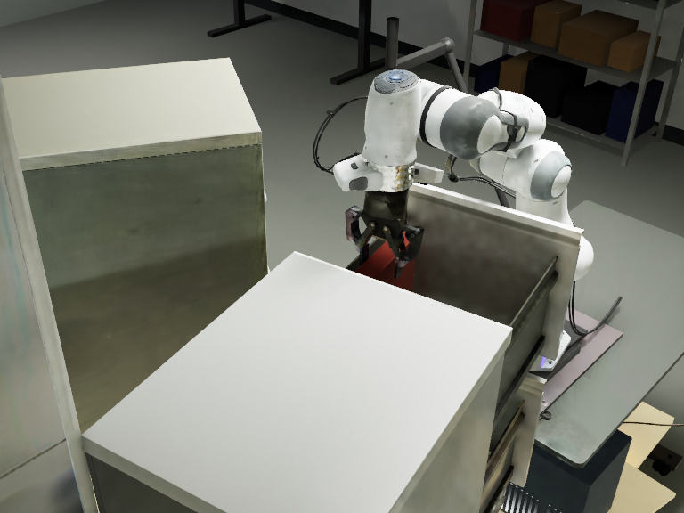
> How far from the camera would you say the spot at pixel (180, 76) is? Round it.
171 cm
> How far from the camera would you say the spot at pixel (520, 492) is? Round it.
257 cm
> How far from the camera would you say the spot at pixel (157, 118) is? Round it.
154 cm
